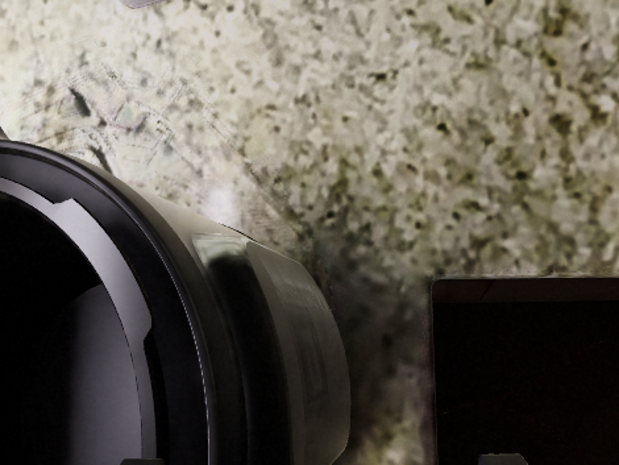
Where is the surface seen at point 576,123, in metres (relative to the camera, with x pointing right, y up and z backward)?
(0.179, 0.073, -0.324)

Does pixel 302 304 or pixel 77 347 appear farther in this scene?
pixel 77 347

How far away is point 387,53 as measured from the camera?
37.3 cm

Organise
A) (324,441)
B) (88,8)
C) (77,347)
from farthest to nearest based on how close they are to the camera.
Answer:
(88,8), (77,347), (324,441)

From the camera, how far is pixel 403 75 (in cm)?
36.6

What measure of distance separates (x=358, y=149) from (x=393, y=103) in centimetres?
4.2

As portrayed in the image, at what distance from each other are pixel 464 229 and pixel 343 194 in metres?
0.090

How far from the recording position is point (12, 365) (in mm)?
326

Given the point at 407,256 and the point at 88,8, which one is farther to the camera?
the point at 88,8

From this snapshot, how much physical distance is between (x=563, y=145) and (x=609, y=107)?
0.038 m

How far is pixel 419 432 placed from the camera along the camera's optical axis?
1.019 ft

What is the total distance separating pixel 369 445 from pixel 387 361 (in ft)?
0.186

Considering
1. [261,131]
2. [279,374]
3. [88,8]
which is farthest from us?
[88,8]

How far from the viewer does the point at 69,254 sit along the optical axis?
30.4 centimetres

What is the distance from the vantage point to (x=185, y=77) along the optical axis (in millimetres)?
421

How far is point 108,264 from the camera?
0.534 feet

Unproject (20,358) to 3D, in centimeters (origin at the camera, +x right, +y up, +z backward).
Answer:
(-19.2, -8.5, -33.1)

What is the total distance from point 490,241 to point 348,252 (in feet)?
0.320

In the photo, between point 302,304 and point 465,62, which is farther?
point 465,62

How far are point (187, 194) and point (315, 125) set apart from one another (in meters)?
0.115

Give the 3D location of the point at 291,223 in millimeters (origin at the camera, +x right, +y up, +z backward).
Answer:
(-13, 7, -366)

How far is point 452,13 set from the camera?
1.198 ft

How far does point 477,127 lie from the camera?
34.2cm
